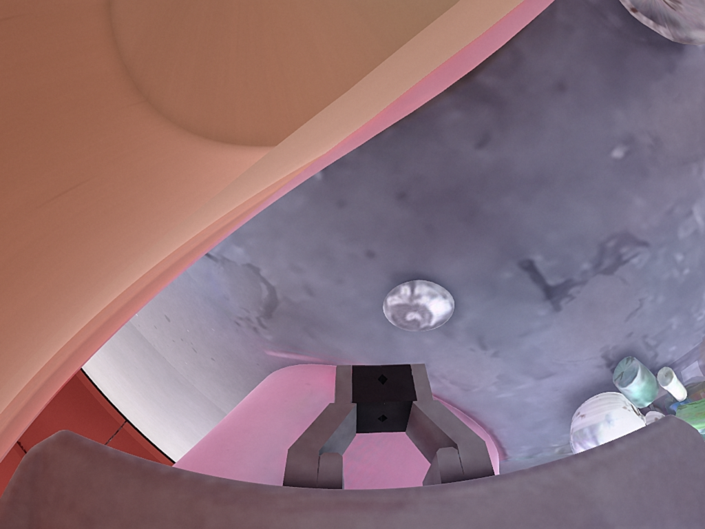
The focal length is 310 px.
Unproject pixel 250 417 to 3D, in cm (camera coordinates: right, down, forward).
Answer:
(-6.2, 9.2, 16.7)

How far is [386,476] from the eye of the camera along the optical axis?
0.414 feet

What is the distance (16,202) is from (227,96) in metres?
0.106

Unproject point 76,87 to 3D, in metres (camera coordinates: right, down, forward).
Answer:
(-0.157, -0.101, 0.108)

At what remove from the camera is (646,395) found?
0.330 feet

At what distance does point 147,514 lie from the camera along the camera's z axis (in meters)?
0.040

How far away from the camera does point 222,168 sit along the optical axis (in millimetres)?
107

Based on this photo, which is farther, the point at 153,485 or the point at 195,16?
the point at 195,16

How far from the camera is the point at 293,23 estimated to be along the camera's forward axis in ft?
0.313

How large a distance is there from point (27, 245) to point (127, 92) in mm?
122

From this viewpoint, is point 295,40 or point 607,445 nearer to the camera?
point 607,445

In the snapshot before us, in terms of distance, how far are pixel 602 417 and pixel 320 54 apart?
212mm

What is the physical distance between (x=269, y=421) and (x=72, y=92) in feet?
0.725

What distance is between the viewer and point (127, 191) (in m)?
0.095

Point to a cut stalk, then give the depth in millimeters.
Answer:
(640,393), 102 millimeters

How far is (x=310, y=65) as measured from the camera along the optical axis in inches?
4.07

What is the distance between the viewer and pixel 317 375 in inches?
7.53

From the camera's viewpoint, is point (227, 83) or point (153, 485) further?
point (227, 83)
